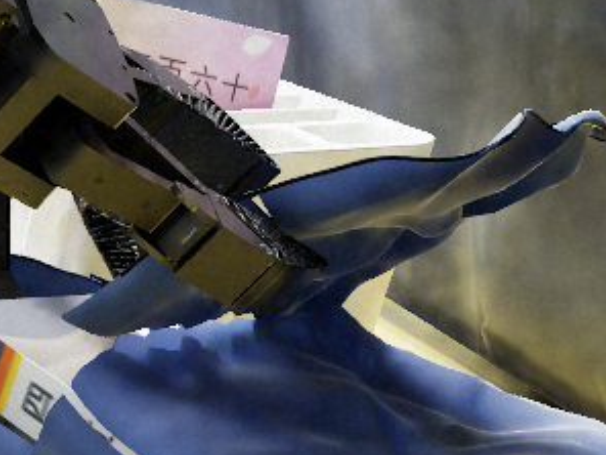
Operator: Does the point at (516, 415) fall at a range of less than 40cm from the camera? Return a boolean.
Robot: False
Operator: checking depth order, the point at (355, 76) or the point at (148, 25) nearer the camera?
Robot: The point at (148, 25)
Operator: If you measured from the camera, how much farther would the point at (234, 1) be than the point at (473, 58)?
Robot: 37.5cm
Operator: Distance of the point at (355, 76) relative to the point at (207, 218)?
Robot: 85.8cm
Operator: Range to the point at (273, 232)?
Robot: 55.9cm
